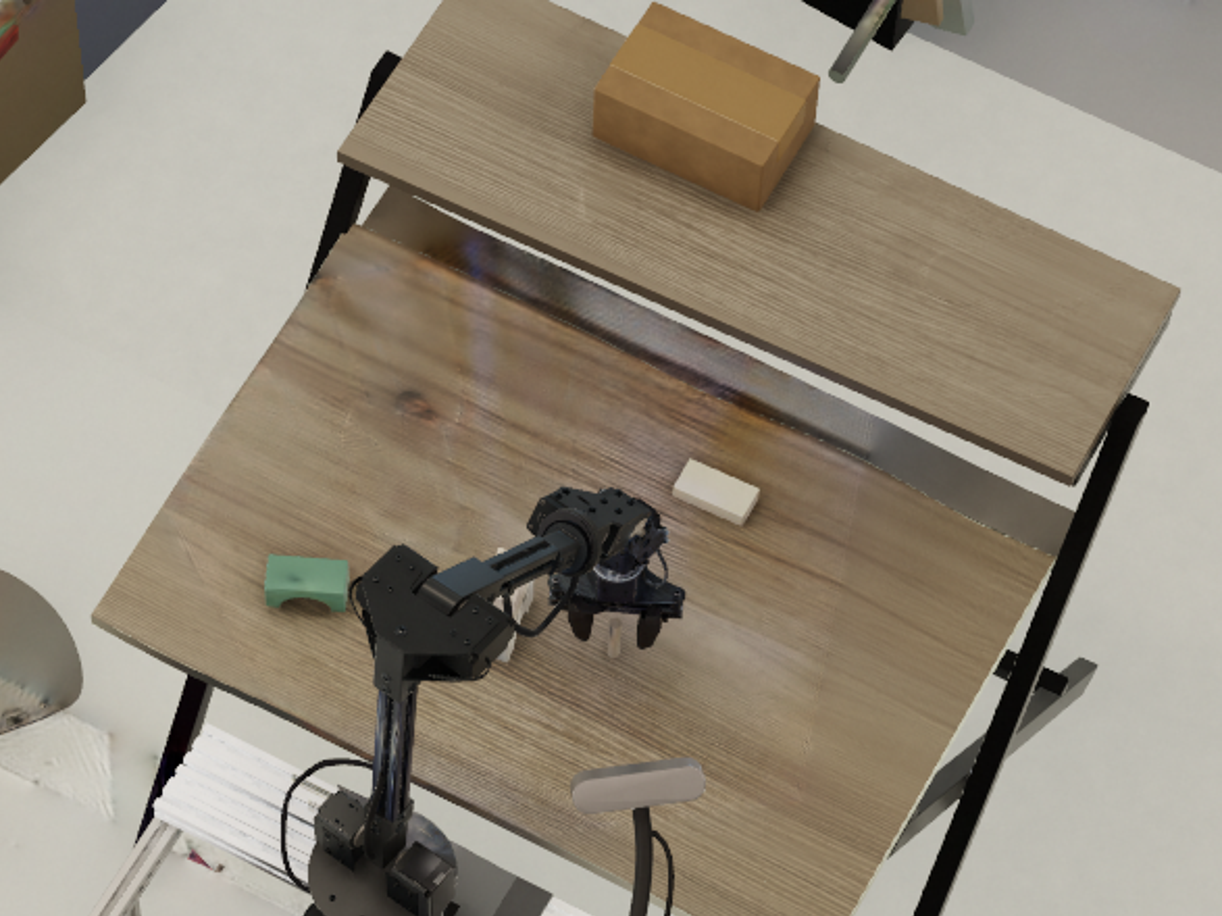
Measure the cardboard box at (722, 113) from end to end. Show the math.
Real span ~ 16.1 cm
Edge pixels: (611, 62), (799, 149)
Span in pixels = sqrt((799 - 611)**2 + (149 - 62)**2) = 207 px
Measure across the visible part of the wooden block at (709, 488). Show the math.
Real span ~ 6.1 cm
Edge pixels: (680, 476), (751, 507)
Span in pixels = sqrt((751 - 680)**2 + (507 - 476)**2) = 77 px
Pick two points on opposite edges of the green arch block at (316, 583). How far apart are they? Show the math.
Real span ~ 6.2 cm
Edge pixels: (266, 580), (347, 586)
Span in pixels = sqrt((347 - 266)**2 + (586 - 580)**2) = 81 px
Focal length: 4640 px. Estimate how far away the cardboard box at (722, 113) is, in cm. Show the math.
Distance from the camera = focal length * real span / span in pixels = 4640 * 16.1 / 207 = 360.9 cm
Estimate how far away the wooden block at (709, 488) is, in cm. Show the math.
Distance from the camera = focal length * real span / span in pixels = 4640 * 6.1 / 77 = 367.6 cm
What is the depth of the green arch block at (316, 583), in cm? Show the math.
Distance from the camera = focal length * real span / span in pixels = 4640 * 6.2 / 81 = 355.2 cm
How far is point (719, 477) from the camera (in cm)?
361.7
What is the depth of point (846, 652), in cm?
356.2
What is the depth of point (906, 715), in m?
3.536
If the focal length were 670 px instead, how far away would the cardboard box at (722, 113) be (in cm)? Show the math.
Distance from the camera = focal length * real span / span in pixels = 670 * 16.1 / 207 = 52.1 cm
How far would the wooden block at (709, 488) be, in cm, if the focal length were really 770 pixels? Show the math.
Distance from the camera = focal length * real span / span in pixels = 770 * 6.1 / 77 = 61.0 cm
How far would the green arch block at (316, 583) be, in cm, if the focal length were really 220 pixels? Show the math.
Distance from the camera = focal length * real span / span in pixels = 220 * 6.2 / 81 = 16.8 cm
